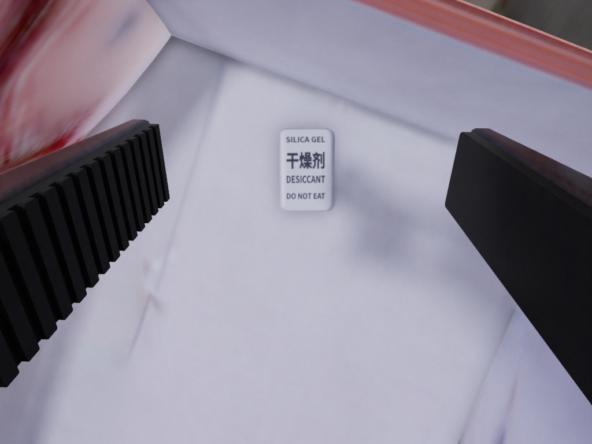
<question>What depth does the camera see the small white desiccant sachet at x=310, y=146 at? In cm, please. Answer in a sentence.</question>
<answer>Relative to the camera, the small white desiccant sachet at x=310, y=146 sits at a depth of 20.0 cm.</answer>
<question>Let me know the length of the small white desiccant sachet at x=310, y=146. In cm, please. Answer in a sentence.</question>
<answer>The span of the small white desiccant sachet at x=310, y=146 along its longest direction is 4.4 cm.</answer>
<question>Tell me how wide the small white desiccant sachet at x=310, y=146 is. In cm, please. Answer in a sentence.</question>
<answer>In reality, the small white desiccant sachet at x=310, y=146 is 2.9 cm wide.</answer>
